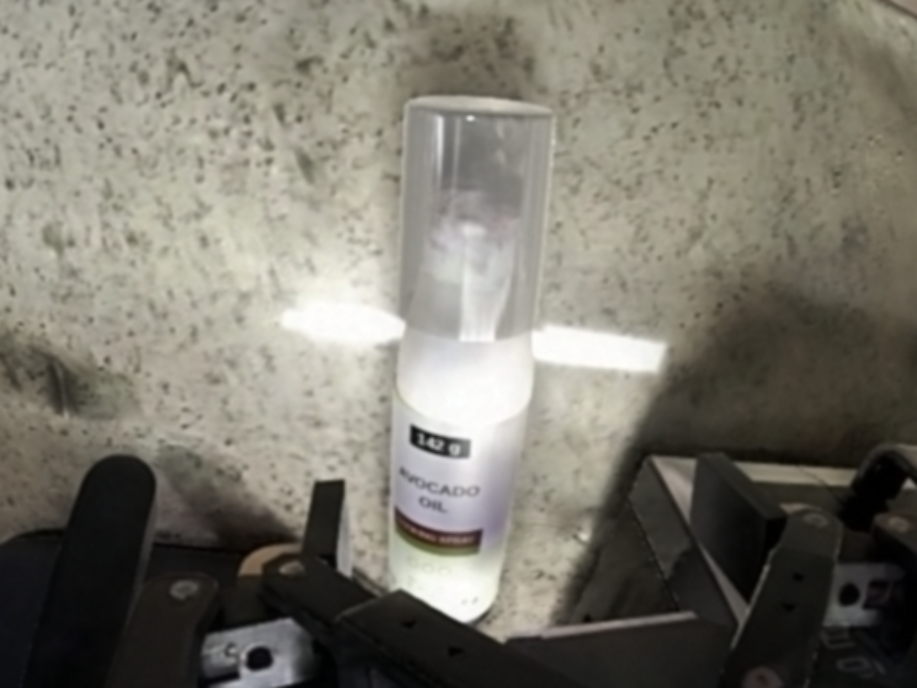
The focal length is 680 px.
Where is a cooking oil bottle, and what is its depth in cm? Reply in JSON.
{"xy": [452, 280], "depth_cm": 21.8}
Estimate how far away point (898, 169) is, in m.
0.249
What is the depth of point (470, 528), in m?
0.268
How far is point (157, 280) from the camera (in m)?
0.265
